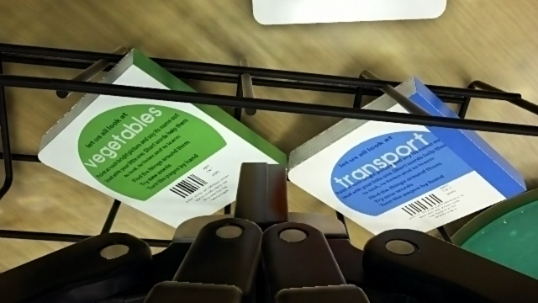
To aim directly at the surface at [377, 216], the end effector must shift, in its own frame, down.
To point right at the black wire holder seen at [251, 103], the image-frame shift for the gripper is up.
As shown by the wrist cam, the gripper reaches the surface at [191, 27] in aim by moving up.
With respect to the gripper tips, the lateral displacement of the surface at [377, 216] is 68 mm right.
